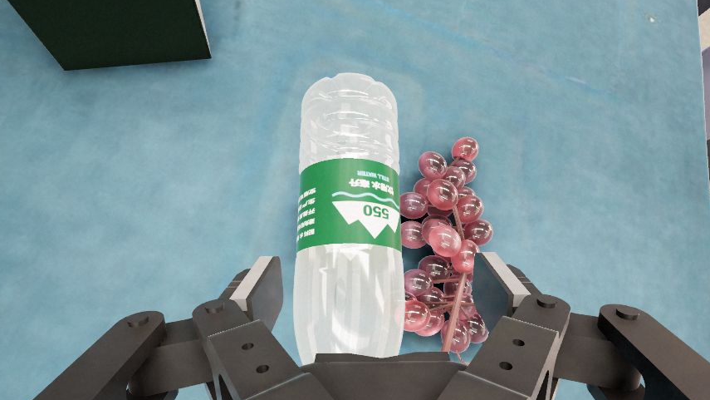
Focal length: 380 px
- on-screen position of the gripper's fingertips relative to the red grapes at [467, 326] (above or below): above
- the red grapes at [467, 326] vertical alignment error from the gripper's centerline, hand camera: down 2.9 inches
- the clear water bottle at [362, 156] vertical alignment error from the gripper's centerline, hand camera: up 1.5 inches
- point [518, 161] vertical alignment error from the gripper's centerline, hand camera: up 0.7 inches
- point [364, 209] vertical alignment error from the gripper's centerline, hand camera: up 0.4 inches
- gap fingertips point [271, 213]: 5.1 inches
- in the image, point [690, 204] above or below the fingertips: above
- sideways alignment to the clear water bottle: left 0.3 inches
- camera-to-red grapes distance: 9.9 inches
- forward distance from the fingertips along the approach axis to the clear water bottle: 3.0 inches
